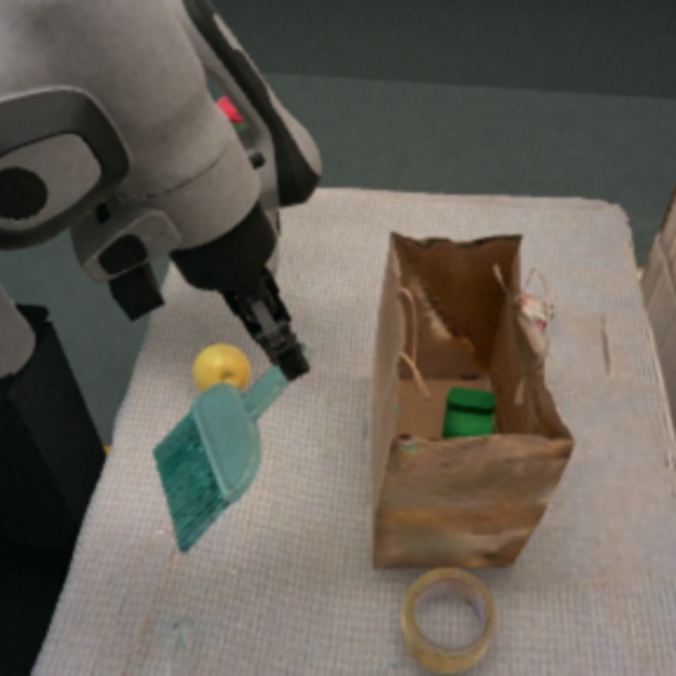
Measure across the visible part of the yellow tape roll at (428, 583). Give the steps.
Real span ~ 9.9 cm
Edge pixels: (401, 620), (495, 620)
Span in the image = 495 - 401 = 94 px
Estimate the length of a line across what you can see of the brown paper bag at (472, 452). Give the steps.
Real span ~ 37.8 cm
Edge pixels: (472, 239), (472, 567)
Span in the image = 567 - 239 = 328 px
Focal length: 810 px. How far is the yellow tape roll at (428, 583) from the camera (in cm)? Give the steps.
Depth = focal length * real span / span in the image = 810 * 9.9 / 94 = 85.3 cm
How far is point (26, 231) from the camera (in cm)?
45.7
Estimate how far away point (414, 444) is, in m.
0.762
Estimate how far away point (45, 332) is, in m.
1.163
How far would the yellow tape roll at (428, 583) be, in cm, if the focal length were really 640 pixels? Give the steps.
Depth = focal length * real span / span in the image = 640 * 9.9 / 94 = 67.4 cm
